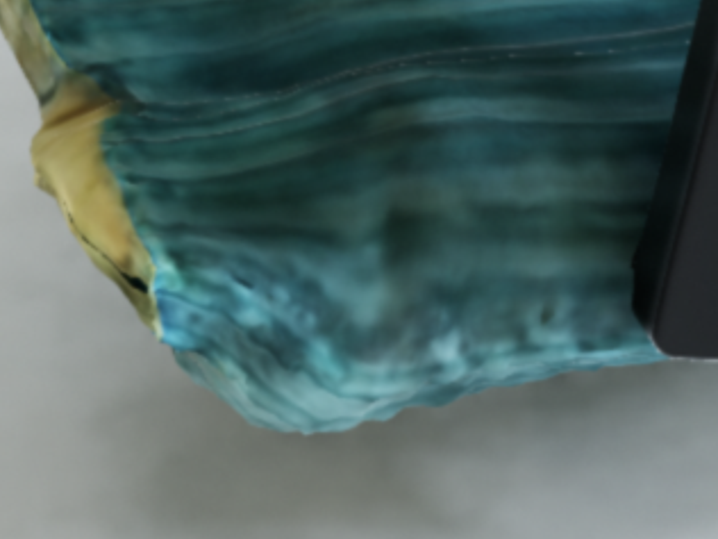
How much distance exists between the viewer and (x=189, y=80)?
423mm

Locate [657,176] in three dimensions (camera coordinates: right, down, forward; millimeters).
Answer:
(23, -7, 401)

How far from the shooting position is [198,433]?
449mm

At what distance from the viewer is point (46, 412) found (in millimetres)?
453

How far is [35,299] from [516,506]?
2.20 inches

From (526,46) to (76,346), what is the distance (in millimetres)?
60

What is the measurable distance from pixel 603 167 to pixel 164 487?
0.185ft

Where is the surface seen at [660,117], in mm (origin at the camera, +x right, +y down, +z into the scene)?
(24, -12, 412)

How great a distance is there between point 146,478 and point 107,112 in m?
0.043

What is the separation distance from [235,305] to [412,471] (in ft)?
0.173

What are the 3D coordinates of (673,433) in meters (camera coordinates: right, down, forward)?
(0.027, 0.014, 0.445)

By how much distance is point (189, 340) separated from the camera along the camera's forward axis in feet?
1.292

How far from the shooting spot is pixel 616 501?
0.437 m

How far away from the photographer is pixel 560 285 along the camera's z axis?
403 millimetres

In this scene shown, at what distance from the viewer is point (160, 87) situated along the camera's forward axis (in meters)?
0.421

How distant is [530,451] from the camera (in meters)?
0.444

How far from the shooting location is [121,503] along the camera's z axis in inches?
17.33
